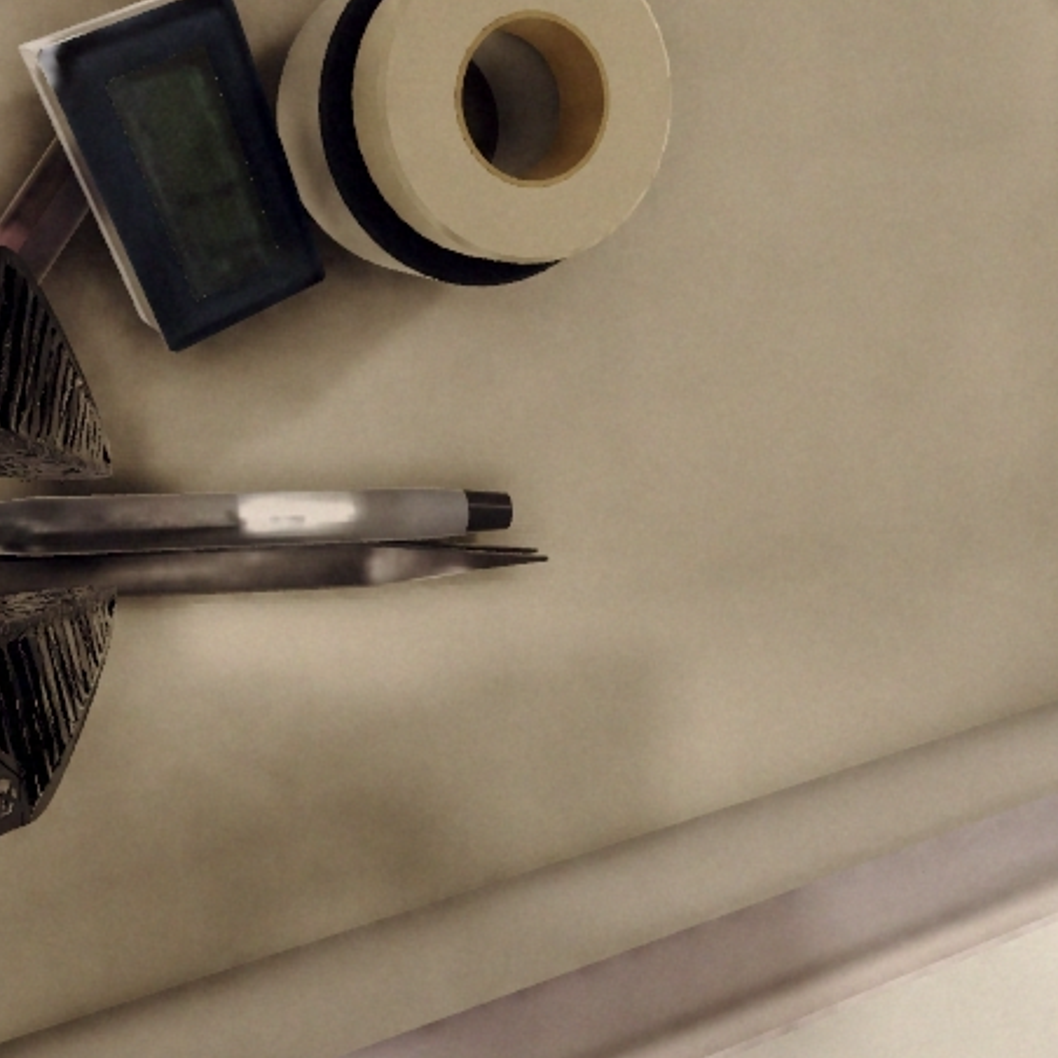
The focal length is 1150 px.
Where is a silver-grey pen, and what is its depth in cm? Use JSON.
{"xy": [366, 523], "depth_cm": 22.1}
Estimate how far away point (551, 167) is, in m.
0.183
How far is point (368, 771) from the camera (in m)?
0.247
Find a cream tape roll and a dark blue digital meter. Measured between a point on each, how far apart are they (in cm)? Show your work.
Cream tape roll: at (619, 106), depth ≈ 17.5 cm
Dark blue digital meter: at (190, 118), depth ≈ 17.7 cm
Difference in the image plane ≈ 6.6 cm
Depth difference = 17.7 − 17.5 = 0.2 cm
Straight-line distance = √(difference in the image plane² + depth difference²) = √(6.6² + 0.2²) = 6.6 cm
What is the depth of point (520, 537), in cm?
24.6
